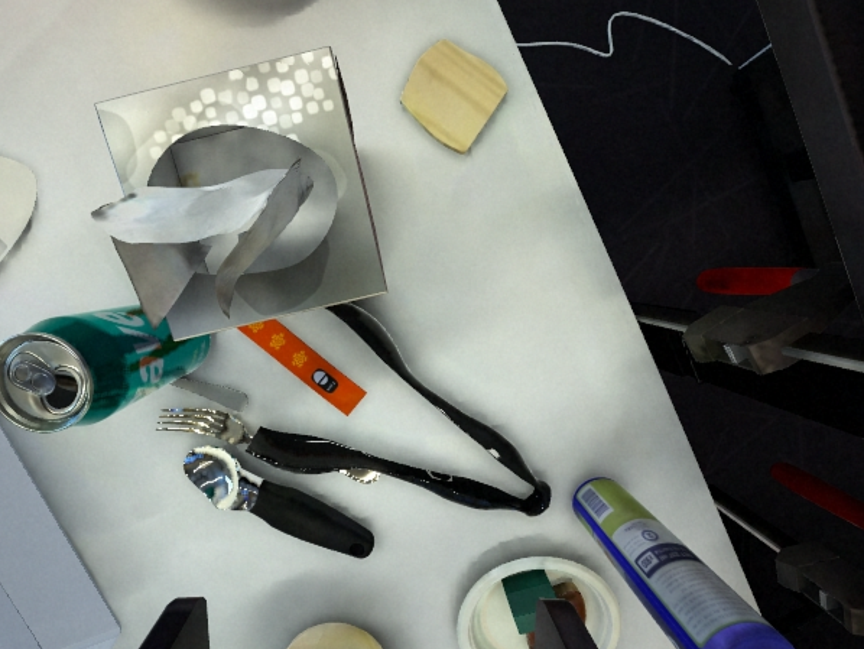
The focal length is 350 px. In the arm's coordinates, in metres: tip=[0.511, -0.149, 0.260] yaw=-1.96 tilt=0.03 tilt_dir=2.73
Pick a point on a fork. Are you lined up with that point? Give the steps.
Fork: pixel (234, 427)
Going straight down, the gripper lands at: (380, 354)
Gap right in the image ≈ -0.129 m
Gap up in the image ≈ -0.064 m
Image right, in the arm's axes = (cos(yaw), sin(yaw)) = (cos(-1.96), sin(-1.96)) = (-0.379, -0.925)
Image up, in the arm's axes = (-sin(yaw), cos(yaw)) = (0.925, -0.379)
Move = gap right × image right + gap up × image up = -0.129 × (-0.379, -0.925) + (-0.064) × (0.925, -0.379) = (-0.010, 0.144) m
Target = tip + move = (0.511, -0.149) + (-0.010, 0.144) = (0.501, -0.005) m
Distance to move = √((-0.010)² + 0.144²) = 0.144 m
Lined up (within 0.02 m)? 0.144 ≥ 0.02, so no
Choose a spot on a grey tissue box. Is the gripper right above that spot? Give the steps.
Grey tissue box: pixel (289, 227)
Going straight down, the gripper lands at: (380, 354)
Gap right in the image ≈ -0.054 m
Gap up in the image ≈ 0.100 m
Image right, in the arm's axes = (cos(yaw), sin(yaw)) = (cos(-1.96), sin(-1.96)) = (-0.379, -0.925)
Image up, in the arm's axes = (-sin(yaw), cos(yaw)) = (0.925, -0.379)
Move = gap right × image right + gap up × image up = -0.054 × (-0.379, -0.925) + 0.100 × (0.925, -0.379) = (0.113, 0.012) m
Target = tip + move = (0.511, -0.149) + (0.113, 0.012) = (0.624, -0.137) m
Distance to move = √(0.113² + 0.012²) = 0.114 m
Lined up (within 0.02 m)? 0.114 ≥ 0.02, so no
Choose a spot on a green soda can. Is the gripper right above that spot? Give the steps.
Green soda can: pixel (81, 350)
Going straight down, the gripper lands at: (380, 354)
Gap right in the image ≈ -0.155 m
Gap up in the image ≈ 0.034 m
Image right, in the arm's axes = (cos(yaw), sin(yaw)) = (cos(-1.96), sin(-1.96)) = (-0.379, -0.925)
Image up, in the arm's axes = (-sin(yaw), cos(yaw)) = (0.925, -0.379)
Move = gap right × image right + gap up × image up = -0.155 × (-0.379, -0.925) + 0.034 × (0.925, -0.379) = (0.090, 0.130) m
Target = tip + move = (0.511, -0.149) + (0.090, 0.130) = (0.601, -0.019) m
Distance to move = √(0.090² + 0.130²) = 0.158 m
Lined up (within 0.02 m)? 0.158 ≥ 0.02, so no
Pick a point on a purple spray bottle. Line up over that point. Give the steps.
Purple spray bottle: pixel (658, 560)
Going straight down, the gripper lands at: (380, 354)
Gap right in the image ≈ 0.186 m
Gap up in the image ≈ -0.119 m
Image right, in the arm's axes = (cos(yaw), sin(yaw)) = (cos(-1.96), sin(-1.96)) = (-0.379, -0.925)
Image up, in the arm's axes = (-sin(yaw), cos(yaw)) = (0.925, -0.379)
Move = gap right × image right + gap up × image up = 0.186 × (-0.379, -0.925) + (-0.119) × (0.925, -0.379) = (-0.181, -0.127) m
Target = tip + move = (0.511, -0.149) + (-0.181, -0.127) = (0.330, -0.276) m
Distance to move = √((-0.181)² + (-0.127)²) = 0.221 m
Already lined up (within 0.02 m)? 0.221 ≥ 0.02, so no
